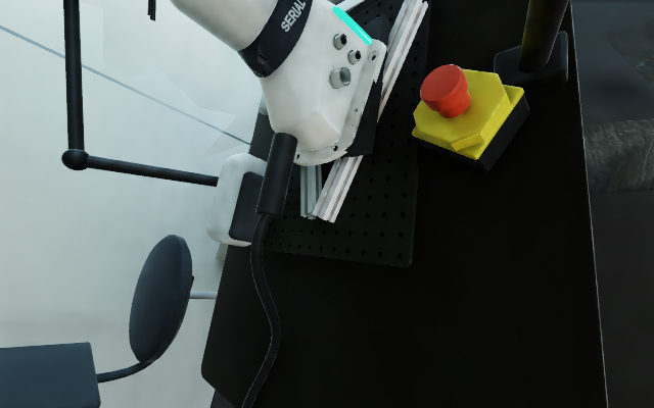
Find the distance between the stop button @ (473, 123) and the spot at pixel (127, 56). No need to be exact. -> It's about 1.64 m.
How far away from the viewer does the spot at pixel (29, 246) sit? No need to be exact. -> The spot at pixel (29, 246) sits about 1.12 m away.
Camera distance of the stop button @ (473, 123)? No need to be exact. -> 0.24 m from the camera.
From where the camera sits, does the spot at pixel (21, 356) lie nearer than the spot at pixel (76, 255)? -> yep
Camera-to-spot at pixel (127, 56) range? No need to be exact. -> Looks like 1.29 m.
